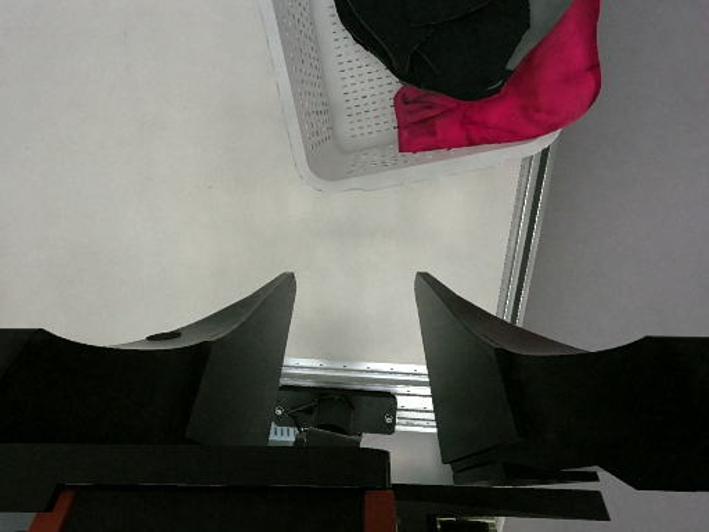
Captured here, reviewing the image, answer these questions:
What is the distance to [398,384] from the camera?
508 mm

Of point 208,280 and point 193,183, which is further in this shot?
point 208,280

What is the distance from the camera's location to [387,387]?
1.666 ft

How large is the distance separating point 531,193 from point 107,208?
598 millimetres

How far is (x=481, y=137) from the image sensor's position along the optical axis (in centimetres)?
32.0

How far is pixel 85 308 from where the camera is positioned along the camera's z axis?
19.62 inches

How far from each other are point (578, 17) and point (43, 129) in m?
0.63

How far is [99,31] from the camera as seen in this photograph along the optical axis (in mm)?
390

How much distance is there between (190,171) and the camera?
43.0cm

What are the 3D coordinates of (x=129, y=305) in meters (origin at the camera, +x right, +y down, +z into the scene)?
(-0.355, 0.062, 0.493)

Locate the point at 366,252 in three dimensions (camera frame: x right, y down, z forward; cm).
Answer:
(1.7, -1.9, 44.9)

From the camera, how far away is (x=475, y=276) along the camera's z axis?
0.45 meters

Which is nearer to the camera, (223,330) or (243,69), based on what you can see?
(223,330)

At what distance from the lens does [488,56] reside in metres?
0.28

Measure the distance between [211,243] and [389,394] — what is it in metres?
0.36

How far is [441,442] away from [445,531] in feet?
0.20

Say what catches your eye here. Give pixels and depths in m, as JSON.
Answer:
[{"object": "white plastic basket", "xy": [312, 166], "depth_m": 0.321}]

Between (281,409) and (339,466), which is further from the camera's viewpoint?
(281,409)
